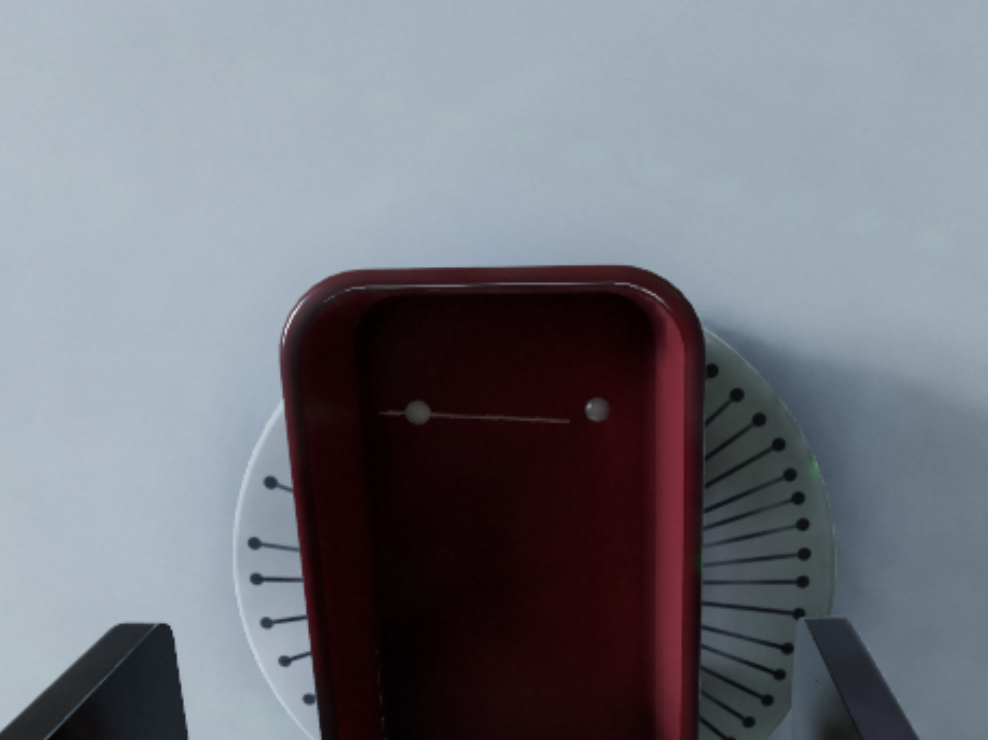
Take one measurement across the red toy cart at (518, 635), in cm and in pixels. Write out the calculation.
Physical size ~ 4.9 cm
Edge pixels: (309, 635), (701, 635)
Apparent size = 701 - 309 = 392 px
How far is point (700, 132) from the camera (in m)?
0.17
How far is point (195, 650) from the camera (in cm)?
20.4
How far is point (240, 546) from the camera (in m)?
0.16
